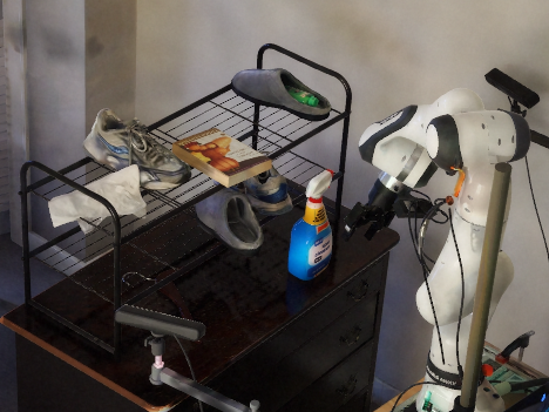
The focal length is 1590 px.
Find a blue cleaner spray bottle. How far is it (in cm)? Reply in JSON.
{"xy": [304, 245], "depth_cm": 378.3}
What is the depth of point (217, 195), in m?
3.736
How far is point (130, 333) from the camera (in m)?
3.612
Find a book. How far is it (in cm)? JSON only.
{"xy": [221, 154], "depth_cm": 364.1}
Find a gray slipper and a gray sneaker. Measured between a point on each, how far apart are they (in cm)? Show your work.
Gray slipper: at (232, 222), depth: about 371.6 cm
Gray sneaker: at (163, 174), depth: about 353.6 cm
Offset in the image plane: about 17.5 cm
Depth offset = 371.6 - 353.6 = 18.0 cm
Distance = sqrt(offset in the image plane^2 + depth offset^2) = sqrt(17.5^2 + 18.0^2) = 25.1 cm
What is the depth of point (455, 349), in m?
3.382
